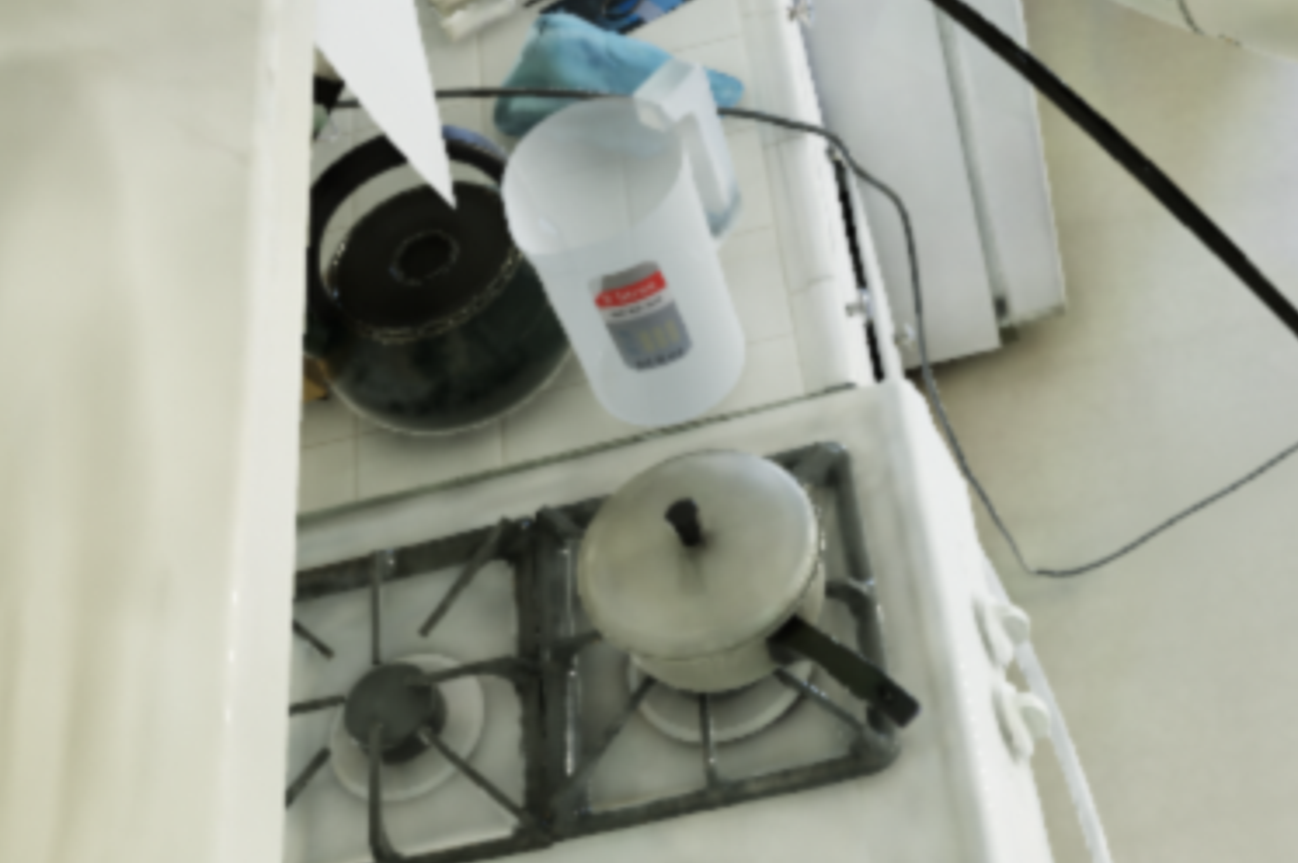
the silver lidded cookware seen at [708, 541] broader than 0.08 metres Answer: yes
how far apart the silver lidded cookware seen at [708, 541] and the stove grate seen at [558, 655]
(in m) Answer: 0.16 metres
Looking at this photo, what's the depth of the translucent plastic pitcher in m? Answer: 1.42 metres
